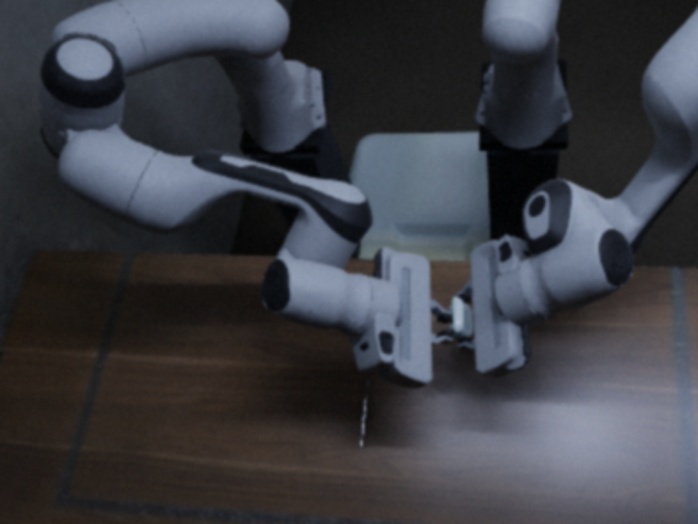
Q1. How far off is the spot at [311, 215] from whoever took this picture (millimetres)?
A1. Roughly 933 millimetres.

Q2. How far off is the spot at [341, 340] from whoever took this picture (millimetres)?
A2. Roughly 1230 millimetres.

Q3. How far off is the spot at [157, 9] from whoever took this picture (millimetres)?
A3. Roughly 1028 millimetres.

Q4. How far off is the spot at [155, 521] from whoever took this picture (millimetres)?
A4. Roughly 1159 millimetres.

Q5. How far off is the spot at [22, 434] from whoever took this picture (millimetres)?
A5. Roughly 1281 millimetres.

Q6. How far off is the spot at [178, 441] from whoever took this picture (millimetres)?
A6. Roughly 1211 millimetres.

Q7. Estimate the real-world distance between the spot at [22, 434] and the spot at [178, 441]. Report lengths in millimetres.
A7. ~310 millimetres

